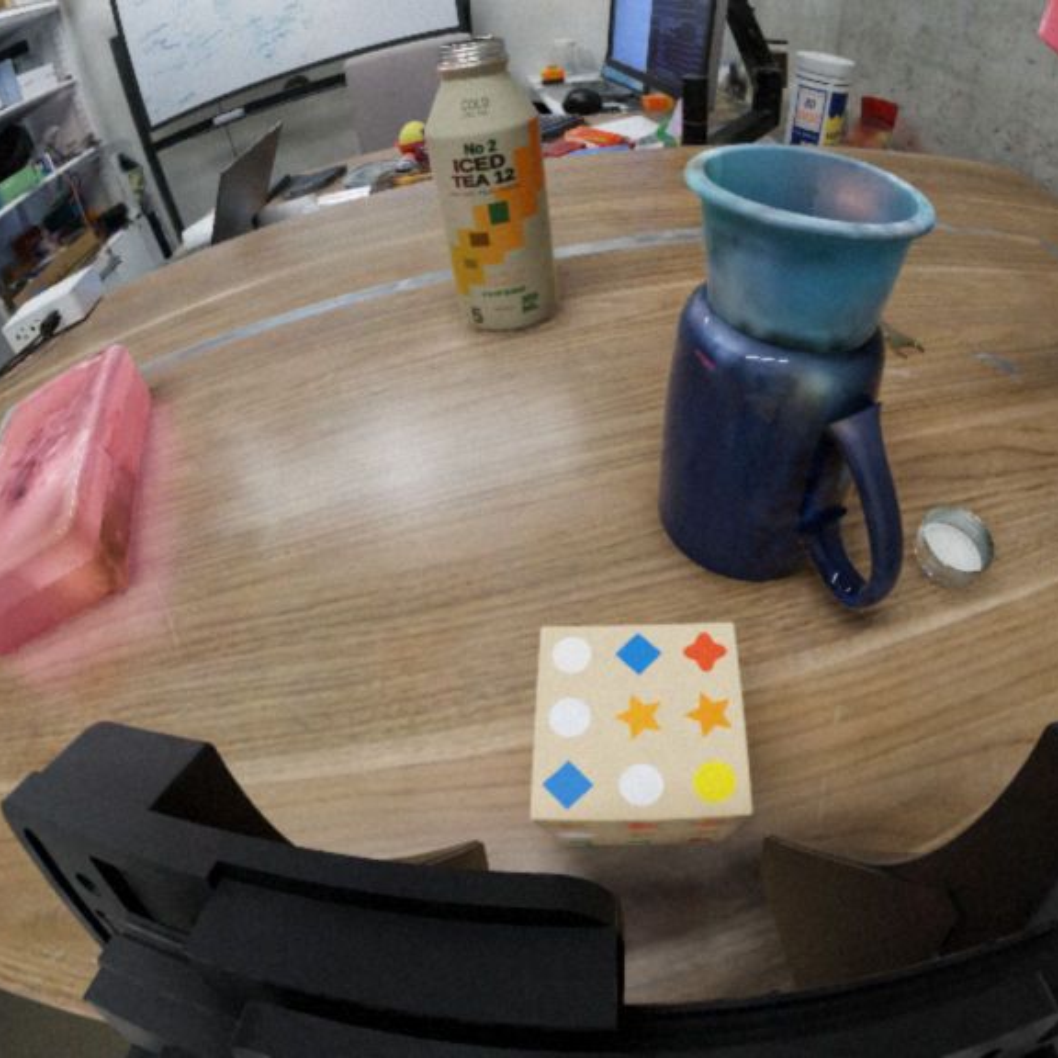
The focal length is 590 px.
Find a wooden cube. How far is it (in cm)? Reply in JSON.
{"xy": [645, 779], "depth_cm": 14.1}
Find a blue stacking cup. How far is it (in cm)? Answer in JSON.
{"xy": [845, 248], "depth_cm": 13.0}
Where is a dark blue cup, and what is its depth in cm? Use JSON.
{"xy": [724, 427], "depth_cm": 18.6}
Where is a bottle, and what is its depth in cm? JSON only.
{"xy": [467, 153], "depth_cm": 26.2}
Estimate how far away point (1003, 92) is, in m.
0.605
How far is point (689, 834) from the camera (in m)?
0.160
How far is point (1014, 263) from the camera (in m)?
0.431
